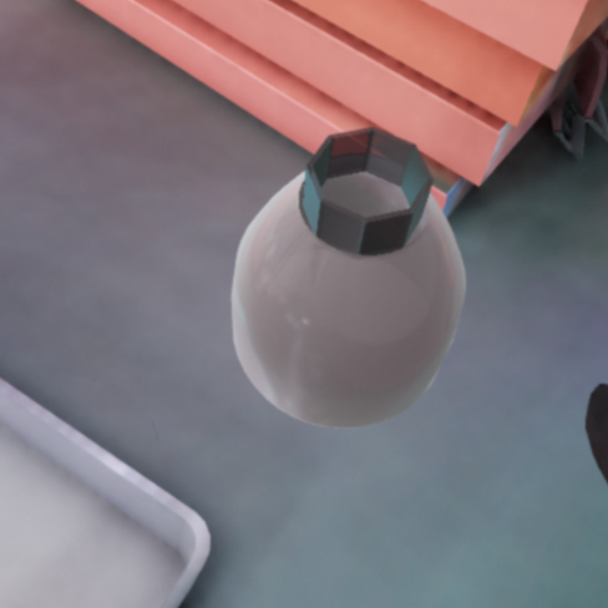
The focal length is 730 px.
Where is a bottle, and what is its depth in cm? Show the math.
Position in the image: (368, 351)
Edge pixels: (247, 227), (455, 331)
Span in the image = sqrt((455 - 247)**2 + (331 - 227)**2) = 233 px
Physical span ~ 6.2 cm
Distance from the camera = focal length * physical span / span in the image = 730 * 6.2 / 233 = 19.4 cm
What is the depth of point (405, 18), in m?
0.216
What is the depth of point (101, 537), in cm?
20.0
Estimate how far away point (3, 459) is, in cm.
21.2
